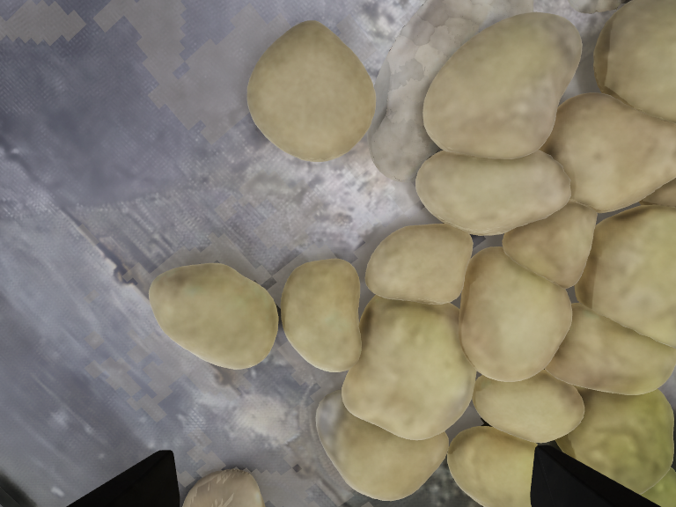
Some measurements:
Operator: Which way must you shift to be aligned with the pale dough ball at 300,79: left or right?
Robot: left
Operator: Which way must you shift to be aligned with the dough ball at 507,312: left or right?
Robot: right
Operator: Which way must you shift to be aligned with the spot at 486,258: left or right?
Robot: right
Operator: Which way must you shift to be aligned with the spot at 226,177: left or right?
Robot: left
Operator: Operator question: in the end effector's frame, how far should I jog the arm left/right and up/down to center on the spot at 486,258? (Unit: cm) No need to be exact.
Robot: right: 8 and down: 2
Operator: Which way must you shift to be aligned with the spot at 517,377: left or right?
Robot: right
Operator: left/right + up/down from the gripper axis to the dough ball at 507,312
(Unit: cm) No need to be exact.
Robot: right: 8 and down: 4
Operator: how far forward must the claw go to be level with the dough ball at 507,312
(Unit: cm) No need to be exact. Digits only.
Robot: 17
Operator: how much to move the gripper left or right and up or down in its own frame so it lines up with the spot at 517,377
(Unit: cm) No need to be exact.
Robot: right: 9 and down: 8
